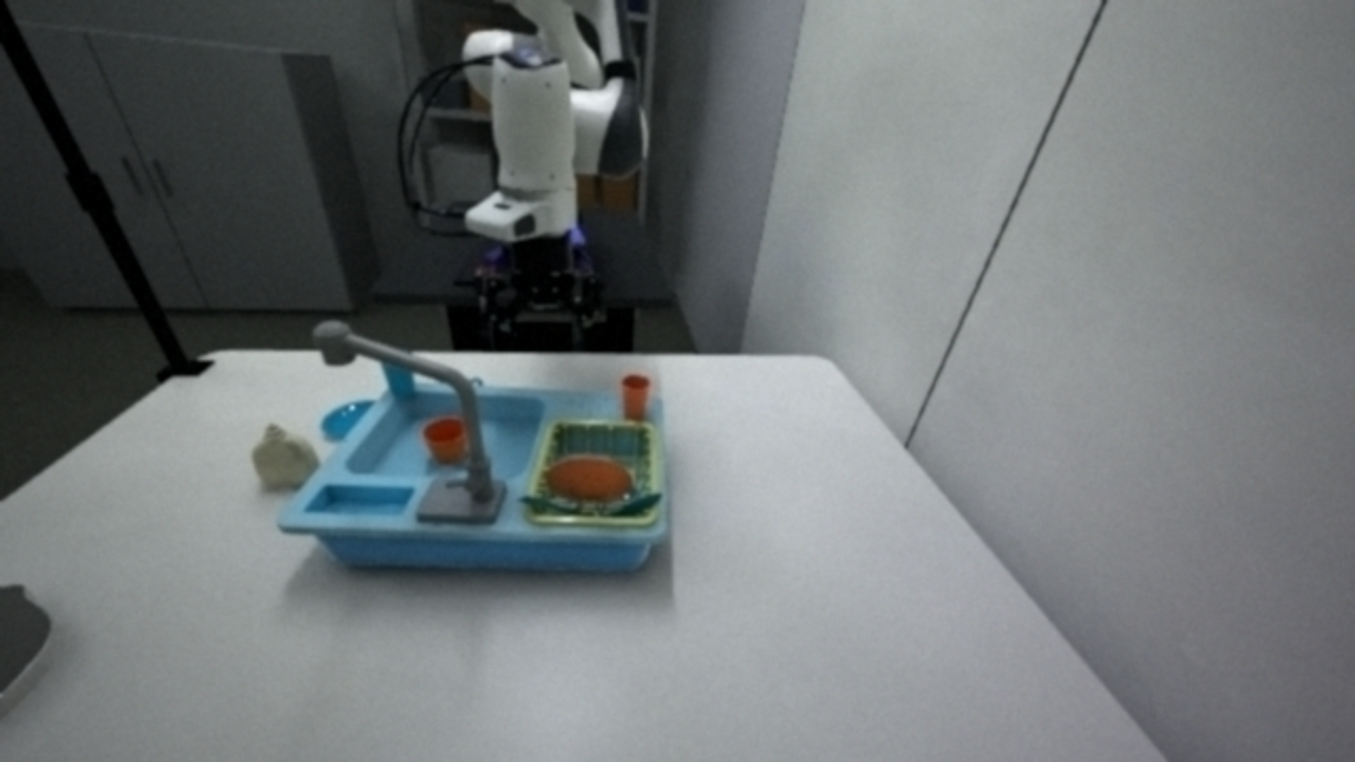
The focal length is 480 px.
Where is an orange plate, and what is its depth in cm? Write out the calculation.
Location: (589, 481)
Endpoints: (546, 480), (633, 480)
Size in pixels = 633 − 546 = 87 px
Real size ≈ 9.5 cm
Distance from the camera = focal length × real size ÷ size in pixels = 480 × 9.5 ÷ 87 = 52.4 cm
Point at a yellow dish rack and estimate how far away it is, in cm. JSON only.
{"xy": [555, 424], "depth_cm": 64.5}
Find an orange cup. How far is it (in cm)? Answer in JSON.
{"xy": [443, 434], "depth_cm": 65.8}
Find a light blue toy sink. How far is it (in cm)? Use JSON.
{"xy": [435, 517], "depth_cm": 49.2}
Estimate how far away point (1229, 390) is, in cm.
41.2
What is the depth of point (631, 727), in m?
0.433
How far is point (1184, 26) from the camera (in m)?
0.443
